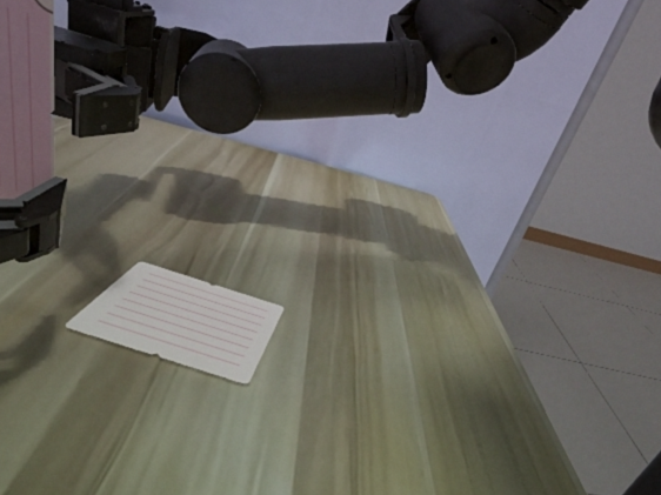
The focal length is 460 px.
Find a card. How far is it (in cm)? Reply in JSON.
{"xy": [174, 308], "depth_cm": 36.9}
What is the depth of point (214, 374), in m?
0.322
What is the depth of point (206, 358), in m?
0.333
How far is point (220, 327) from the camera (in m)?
0.365
